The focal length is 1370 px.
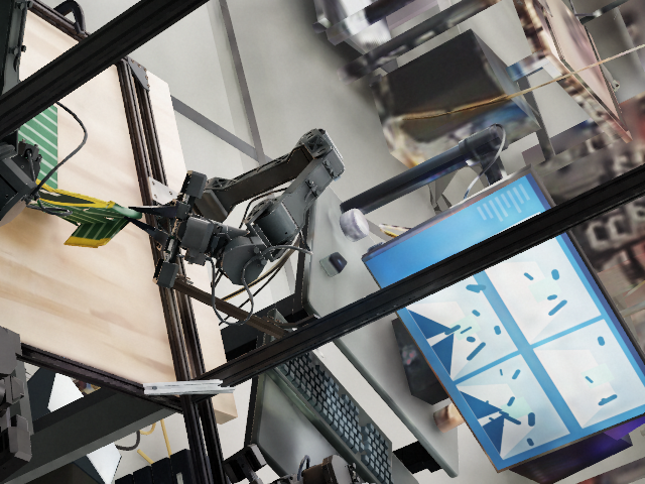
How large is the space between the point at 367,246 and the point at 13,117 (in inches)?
63.49

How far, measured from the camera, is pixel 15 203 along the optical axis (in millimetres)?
1769

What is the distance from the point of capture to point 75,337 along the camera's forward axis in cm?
219.2

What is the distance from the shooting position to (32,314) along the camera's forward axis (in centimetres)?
212.1

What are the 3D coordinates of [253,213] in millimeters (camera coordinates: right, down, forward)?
(-108, -45, 2149)

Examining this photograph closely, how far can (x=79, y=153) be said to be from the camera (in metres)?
2.450

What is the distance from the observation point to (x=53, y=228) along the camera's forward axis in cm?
227.6

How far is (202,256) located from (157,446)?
1914 mm

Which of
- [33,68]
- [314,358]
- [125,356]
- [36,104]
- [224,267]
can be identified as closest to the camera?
[36,104]

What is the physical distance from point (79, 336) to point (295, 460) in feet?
1.811

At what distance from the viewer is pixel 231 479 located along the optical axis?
208.8 centimetres

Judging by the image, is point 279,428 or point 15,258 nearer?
point 15,258

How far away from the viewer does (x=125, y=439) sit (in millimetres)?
3774

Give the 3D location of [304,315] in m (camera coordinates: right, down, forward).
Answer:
(-0.035, 0.145, 2.718)

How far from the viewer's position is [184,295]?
2519 millimetres

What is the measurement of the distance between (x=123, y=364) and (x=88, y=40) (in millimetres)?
880

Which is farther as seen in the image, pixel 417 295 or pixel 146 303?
pixel 146 303
